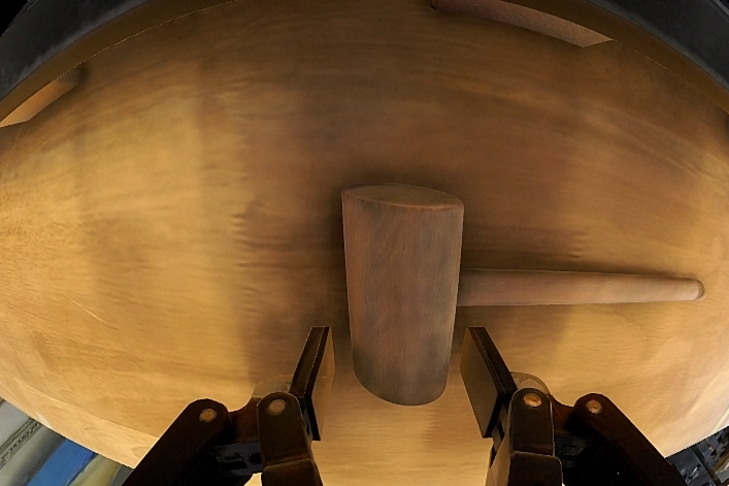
Query: For the gripper to line up with the point at [664, 167], what vertical move in the gripper frame is needed?
Result: Moving 0.081 meters up aligns it.
Query: In this wrist-cam shot, should you move up or down to point straight at the point at [615, 388]?
Result: Head down to aim at the point at [615, 388].
Query: To grab the point at [664, 167], do I steer left or right?
Result: right
Query: Say whether the point at [711, 318] is left of the gripper. (yes/no)
Result: no
Query: Does the end effector need a leftward or rightward shift to align with the point at [615, 388]?
Result: Hmm, right.
Query: From where this photo was taken, how far away is the point at [615, 388]?
Result: I'd estimate 0.146 meters.
Query: How deep is the point at [711, 318] relative to the fingertips, in the gripper's pointing direction?
Result: That'd be 0.006 meters.
Query: If the hand keeps moving straight where it points, how far until the fingertips are level with the point at [664, 167]?
Result: 0.005 meters along the approach axis.
